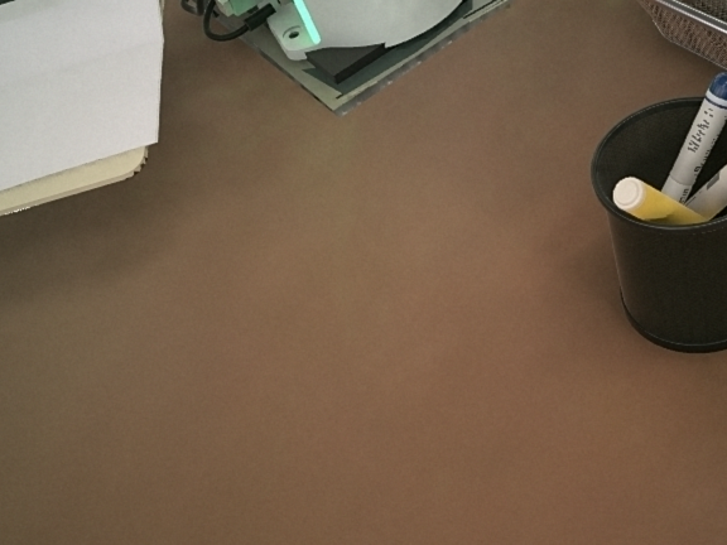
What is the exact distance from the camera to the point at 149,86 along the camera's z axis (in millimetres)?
653

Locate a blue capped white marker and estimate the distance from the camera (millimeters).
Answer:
(696, 154), 497 millimeters

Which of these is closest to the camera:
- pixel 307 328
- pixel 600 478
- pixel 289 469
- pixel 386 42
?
pixel 600 478

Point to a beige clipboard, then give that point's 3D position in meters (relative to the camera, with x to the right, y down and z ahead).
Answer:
(88, 172), at (-0.164, -0.060, 0.620)

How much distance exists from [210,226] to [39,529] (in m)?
0.230

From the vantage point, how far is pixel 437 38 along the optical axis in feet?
2.508

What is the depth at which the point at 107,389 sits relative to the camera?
2.091 ft

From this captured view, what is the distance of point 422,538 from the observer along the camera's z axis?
505mm

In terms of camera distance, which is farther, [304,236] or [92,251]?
[92,251]

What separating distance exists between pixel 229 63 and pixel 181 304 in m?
0.254

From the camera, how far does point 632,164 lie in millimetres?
525

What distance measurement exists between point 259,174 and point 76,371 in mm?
186

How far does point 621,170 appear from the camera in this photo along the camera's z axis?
1.711 feet

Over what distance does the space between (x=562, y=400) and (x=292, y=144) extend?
306mm

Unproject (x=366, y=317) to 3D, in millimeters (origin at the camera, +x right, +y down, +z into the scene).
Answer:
(2, 27, 611)

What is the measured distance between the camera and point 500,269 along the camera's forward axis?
604mm

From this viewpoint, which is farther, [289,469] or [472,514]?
[289,469]

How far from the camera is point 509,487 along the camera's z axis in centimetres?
50.8

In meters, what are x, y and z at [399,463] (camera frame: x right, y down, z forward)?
(0.019, 0.100, 0.537)
